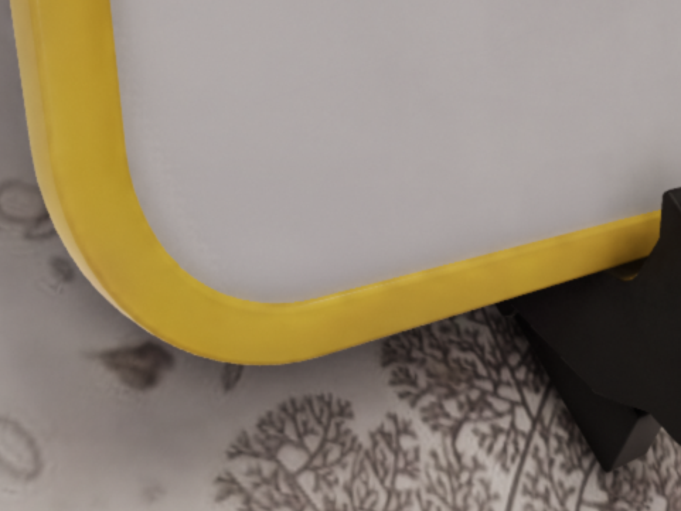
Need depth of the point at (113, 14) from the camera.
7.2 cm
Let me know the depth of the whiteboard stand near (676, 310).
10.2 cm
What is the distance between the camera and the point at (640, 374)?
10.8 cm
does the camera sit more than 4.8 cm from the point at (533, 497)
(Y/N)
Y
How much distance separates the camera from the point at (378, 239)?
9.1 cm
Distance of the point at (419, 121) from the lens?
9.1 cm
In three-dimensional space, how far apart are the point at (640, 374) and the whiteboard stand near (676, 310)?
1.1 cm
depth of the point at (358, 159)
8.8 cm
